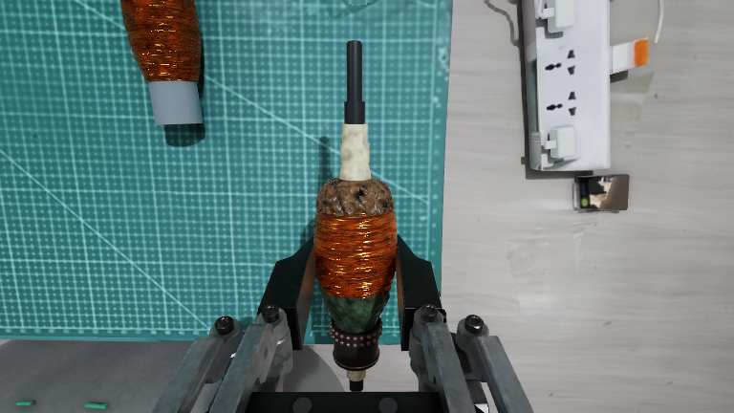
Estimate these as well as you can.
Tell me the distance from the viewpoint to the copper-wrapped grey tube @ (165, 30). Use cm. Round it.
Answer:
Approx. 18 cm.
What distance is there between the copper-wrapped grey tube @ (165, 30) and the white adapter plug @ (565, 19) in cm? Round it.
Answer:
Approx. 46 cm.
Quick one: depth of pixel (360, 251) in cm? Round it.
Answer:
Approx. 14 cm.
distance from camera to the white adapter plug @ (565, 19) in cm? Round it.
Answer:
Approx. 43 cm.
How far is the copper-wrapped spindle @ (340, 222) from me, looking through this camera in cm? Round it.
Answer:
Approx. 14 cm.
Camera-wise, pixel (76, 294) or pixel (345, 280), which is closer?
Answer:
Pixel (345, 280).
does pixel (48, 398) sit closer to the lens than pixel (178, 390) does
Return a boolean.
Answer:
False
